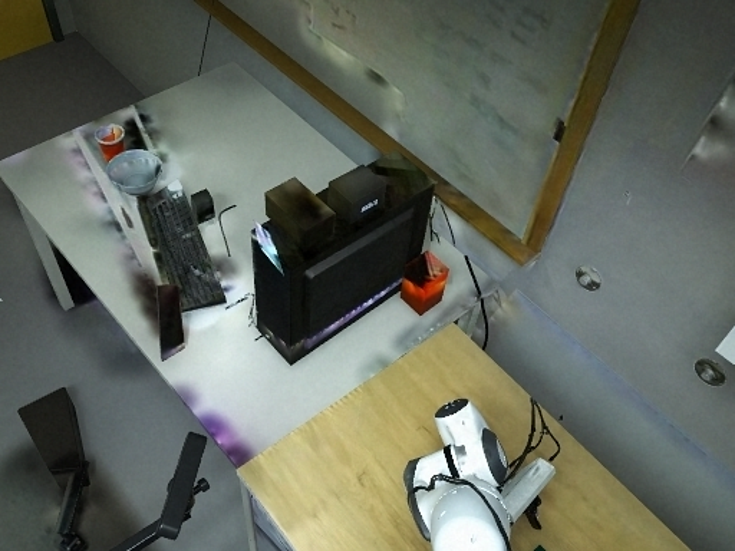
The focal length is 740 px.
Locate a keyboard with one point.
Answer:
(175, 223)

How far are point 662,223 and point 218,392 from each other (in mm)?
1136

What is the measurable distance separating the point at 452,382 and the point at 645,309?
0.51 metres

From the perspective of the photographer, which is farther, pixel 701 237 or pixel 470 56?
pixel 470 56

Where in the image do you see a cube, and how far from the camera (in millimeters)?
(429, 277), 1965 millimeters

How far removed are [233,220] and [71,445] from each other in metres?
0.92

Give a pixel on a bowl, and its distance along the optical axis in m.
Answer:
(142, 167), 2.305 m

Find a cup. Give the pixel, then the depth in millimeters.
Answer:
[108,139], 2289 millimeters

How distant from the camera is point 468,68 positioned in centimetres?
183.8

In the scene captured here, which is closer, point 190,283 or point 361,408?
point 361,408

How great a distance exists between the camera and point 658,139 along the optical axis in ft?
5.03

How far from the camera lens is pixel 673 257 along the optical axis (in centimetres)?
165.6

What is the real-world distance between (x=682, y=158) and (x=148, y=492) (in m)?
1.92

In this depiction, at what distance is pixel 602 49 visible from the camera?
1.50 metres

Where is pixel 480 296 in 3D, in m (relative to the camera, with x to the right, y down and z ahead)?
(0.325, 0.060, 2.126)

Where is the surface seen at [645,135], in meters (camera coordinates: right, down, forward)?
(0.585, -0.295, 1.553)

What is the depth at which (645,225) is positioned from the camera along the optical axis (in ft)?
5.49

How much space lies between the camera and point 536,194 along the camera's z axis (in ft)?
6.17

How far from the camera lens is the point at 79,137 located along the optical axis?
2404 millimetres

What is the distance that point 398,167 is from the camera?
6.060 ft

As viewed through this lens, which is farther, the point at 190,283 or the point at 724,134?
the point at 190,283

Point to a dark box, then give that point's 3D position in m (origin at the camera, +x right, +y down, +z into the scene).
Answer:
(289, 210), at (-0.173, -0.144, 1.625)

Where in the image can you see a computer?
(350, 257)
